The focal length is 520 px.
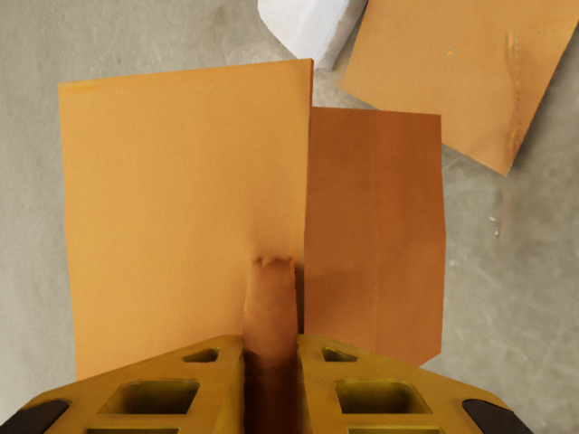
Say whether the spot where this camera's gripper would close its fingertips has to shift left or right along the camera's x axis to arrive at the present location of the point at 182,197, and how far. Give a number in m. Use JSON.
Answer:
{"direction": "left", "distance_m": 0.018}

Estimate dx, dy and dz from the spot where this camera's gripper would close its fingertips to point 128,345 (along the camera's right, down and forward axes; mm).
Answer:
(-33, 2, 19)

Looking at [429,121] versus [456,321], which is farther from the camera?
[456,321]

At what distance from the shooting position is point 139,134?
107 mm

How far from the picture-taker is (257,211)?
3.72 inches

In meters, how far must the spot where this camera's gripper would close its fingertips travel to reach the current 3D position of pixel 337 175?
0.11

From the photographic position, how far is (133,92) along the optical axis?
107mm

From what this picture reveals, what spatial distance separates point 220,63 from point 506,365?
32.1 cm

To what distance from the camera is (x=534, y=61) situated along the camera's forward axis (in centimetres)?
25.9

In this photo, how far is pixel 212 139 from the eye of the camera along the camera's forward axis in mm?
99

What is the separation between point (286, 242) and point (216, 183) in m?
0.02

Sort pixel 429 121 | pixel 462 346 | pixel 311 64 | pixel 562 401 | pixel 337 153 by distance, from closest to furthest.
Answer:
pixel 311 64
pixel 337 153
pixel 429 121
pixel 562 401
pixel 462 346

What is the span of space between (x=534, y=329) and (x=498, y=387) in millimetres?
46

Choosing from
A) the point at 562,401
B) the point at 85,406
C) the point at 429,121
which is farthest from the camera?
the point at 562,401

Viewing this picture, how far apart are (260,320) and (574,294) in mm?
241

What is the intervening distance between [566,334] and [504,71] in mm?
144

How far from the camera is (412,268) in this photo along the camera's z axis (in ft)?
0.75

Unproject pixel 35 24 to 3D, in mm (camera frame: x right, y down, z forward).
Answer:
(-351, -266, 712)

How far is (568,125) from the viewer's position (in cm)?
25.8

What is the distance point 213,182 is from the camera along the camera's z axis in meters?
0.10

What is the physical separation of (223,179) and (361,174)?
0.361 feet

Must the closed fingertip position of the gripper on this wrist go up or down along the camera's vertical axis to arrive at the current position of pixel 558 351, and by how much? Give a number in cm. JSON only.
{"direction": "down", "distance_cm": 4.6}

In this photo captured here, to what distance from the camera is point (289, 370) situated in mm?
85

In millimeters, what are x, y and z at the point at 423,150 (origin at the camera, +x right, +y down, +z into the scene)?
(61, -30, 232)

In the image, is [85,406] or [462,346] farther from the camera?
[462,346]

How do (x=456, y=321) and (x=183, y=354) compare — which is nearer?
(x=183, y=354)

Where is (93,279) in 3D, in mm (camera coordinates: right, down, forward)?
(-45, 14, 117)
